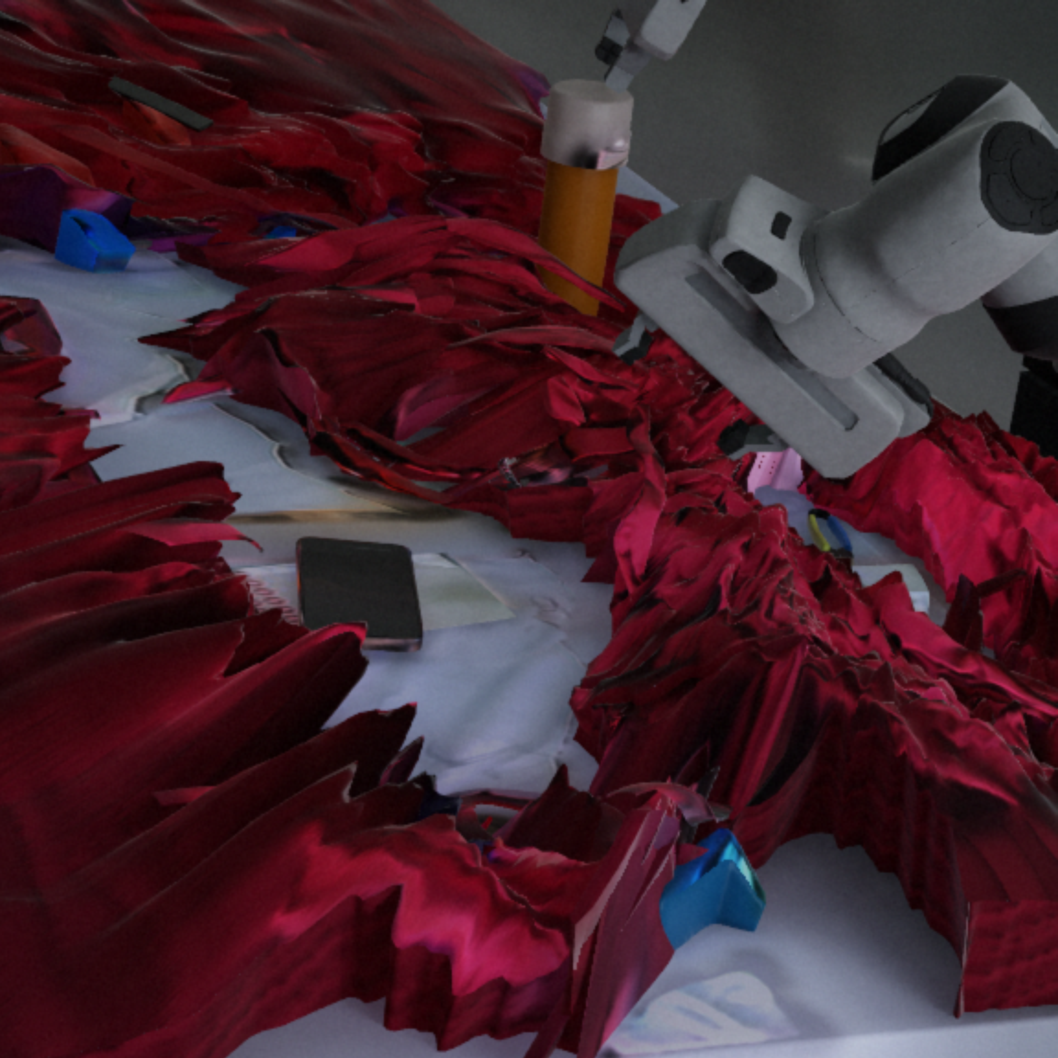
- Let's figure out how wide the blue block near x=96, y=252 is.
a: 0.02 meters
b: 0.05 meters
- b
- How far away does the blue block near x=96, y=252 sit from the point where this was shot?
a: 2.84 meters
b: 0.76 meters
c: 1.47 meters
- a
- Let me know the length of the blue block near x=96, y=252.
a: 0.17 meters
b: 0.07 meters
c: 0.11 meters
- b
